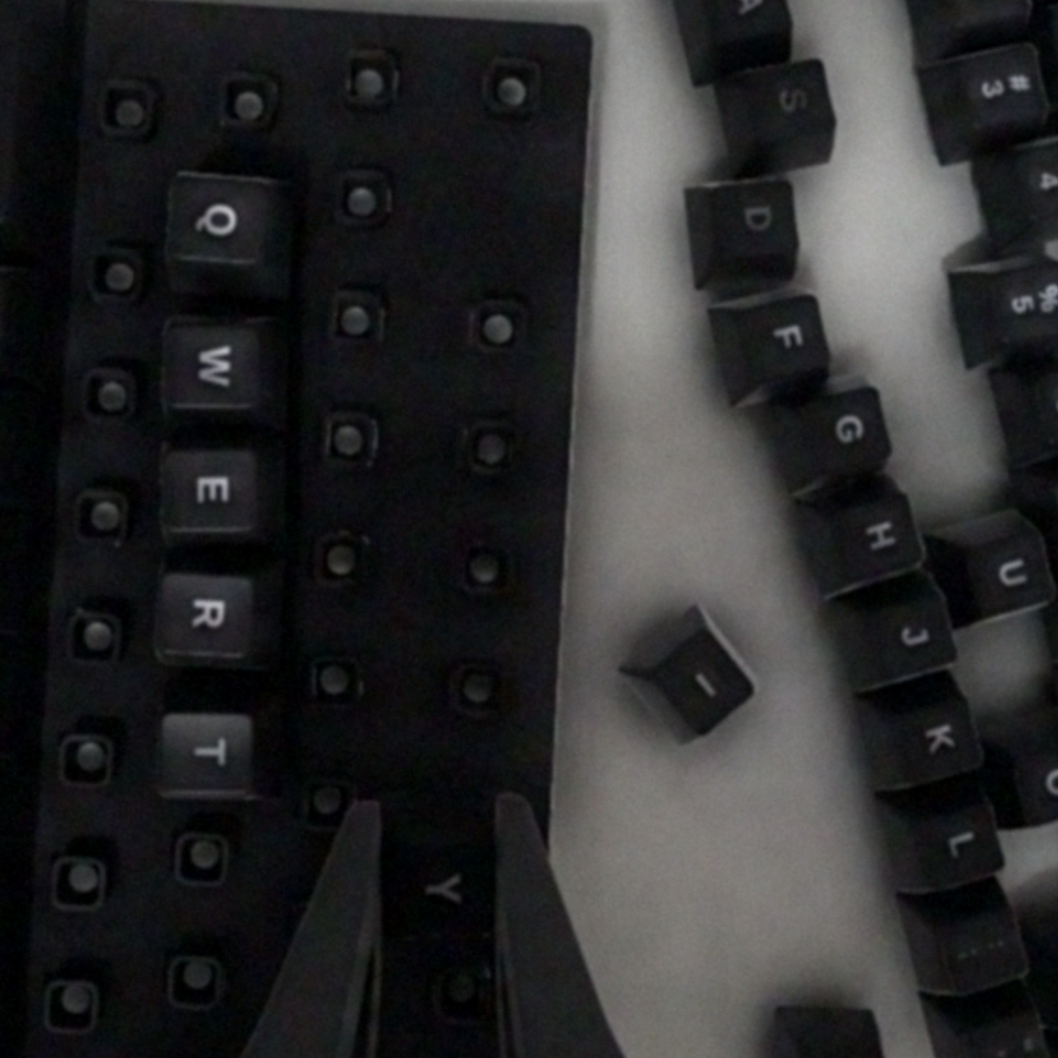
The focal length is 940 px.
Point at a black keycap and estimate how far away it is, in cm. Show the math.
Pixel: (839, 438)
Edges: (819, 384), (843, 481)
Size in the image = √((843 − 819)² + (481 − 384)²) = 100 px
True size ≈ 1.7 cm
Depth = focal length × true size / size in the image = 940 × 1.7 / 100 = 16.0 cm
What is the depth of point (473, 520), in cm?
15.1
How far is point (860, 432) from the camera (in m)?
0.16
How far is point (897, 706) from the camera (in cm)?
16.0
